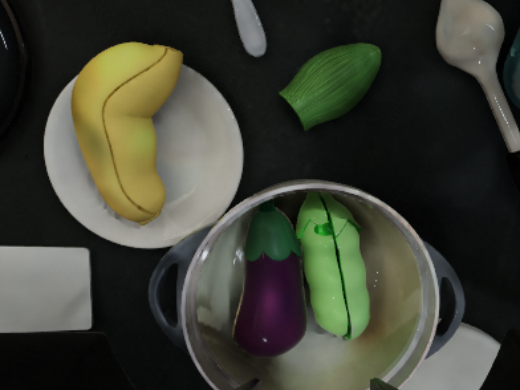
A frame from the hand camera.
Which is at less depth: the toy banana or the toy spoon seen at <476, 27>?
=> The toy banana
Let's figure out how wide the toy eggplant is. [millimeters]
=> 32 mm
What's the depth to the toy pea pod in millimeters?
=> 205 mm
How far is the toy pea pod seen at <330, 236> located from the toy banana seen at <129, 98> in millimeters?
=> 115 mm
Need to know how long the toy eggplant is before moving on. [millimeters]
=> 73 mm
